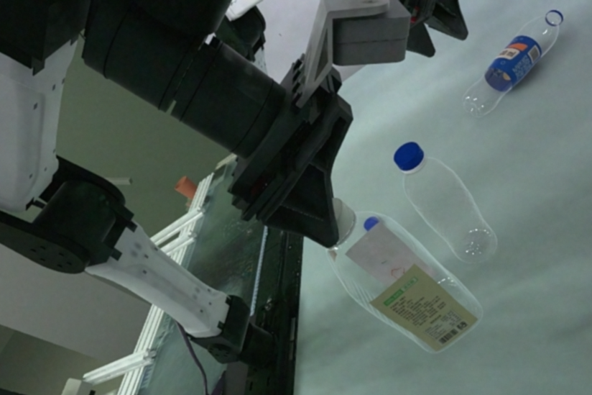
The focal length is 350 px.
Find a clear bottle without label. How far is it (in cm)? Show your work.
Pixel: (444, 203)
Edge pixels: (429, 225), (470, 194)
Apparent size = √((470 − 429)² + (225 − 194)²) = 51 px
Physical size ≈ 6.0 cm
Distance = focal length × physical size / apparent size = 350 × 6.0 / 51 = 41.2 cm
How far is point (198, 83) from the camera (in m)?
0.201
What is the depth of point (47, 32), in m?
0.173
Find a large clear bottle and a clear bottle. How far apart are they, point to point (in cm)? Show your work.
Large clear bottle: pixel (429, 291), depth ≈ 32.8 cm
Clear bottle: pixel (511, 69), depth ≈ 59.8 cm
Offset across the image ≈ 40.5 cm
Depth offset = 59.8 − 32.8 = 27.0 cm
Total distance = √(offset across the image² + depth offset²) = √(40.5² + 27.0²) = 48.7 cm
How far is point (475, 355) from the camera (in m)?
0.421
